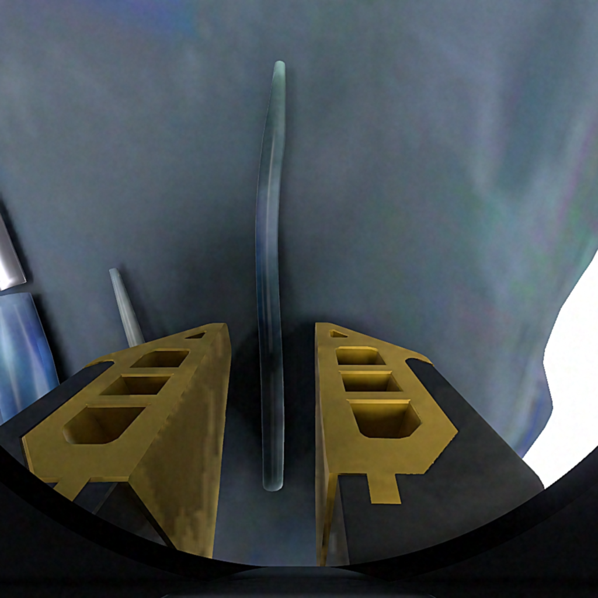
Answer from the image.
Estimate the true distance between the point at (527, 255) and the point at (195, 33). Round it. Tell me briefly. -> Around 5 inches.
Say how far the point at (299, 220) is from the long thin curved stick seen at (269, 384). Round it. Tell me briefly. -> About 2 inches, straight-line.
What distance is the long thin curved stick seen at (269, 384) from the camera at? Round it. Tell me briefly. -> 4 inches, roughly.
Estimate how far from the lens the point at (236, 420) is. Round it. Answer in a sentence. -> I'd estimate 4 inches.
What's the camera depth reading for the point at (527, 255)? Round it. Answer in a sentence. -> The camera is 4 inches from the point at (527, 255).
